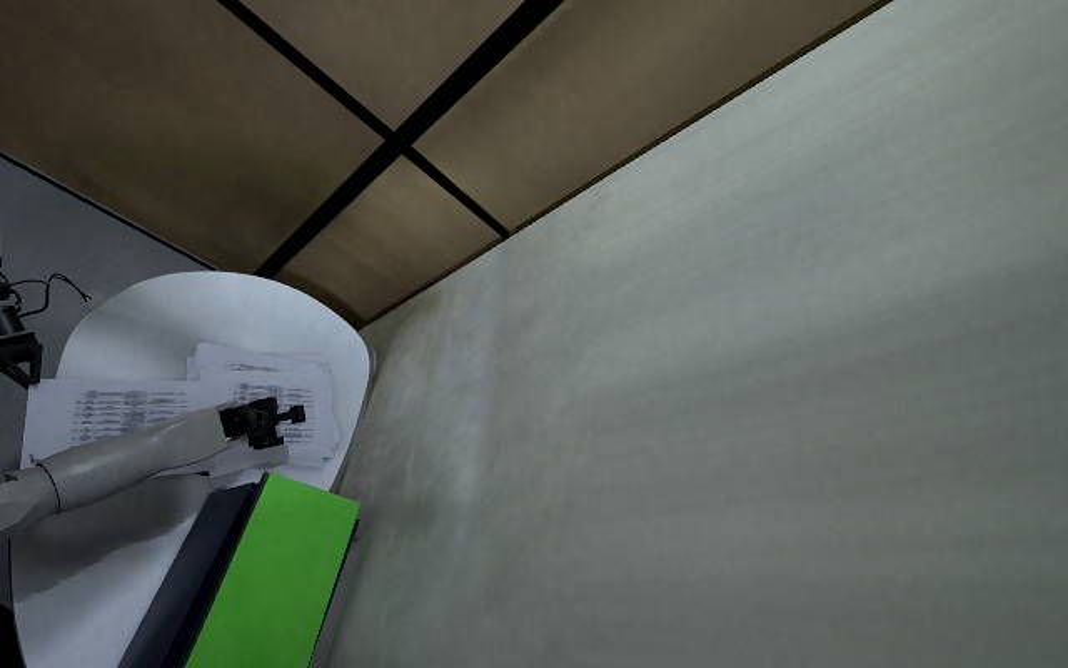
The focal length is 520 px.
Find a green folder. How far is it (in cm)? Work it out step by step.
Pixel: (257, 576)
Edges: (223, 568), (326, 604)
Apparent size = sqrt((326 - 223)**2 + (604 - 568)**2) = 109 px
Real size ~ 21.9 cm
Depth = focal length * real size / apparent size = 520 * 21.9 / 109 = 104.5 cm
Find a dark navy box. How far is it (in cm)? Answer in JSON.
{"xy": [194, 571], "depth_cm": 99.3}
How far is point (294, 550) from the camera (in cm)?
104.9
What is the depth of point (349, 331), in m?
1.606
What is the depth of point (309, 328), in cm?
151.4
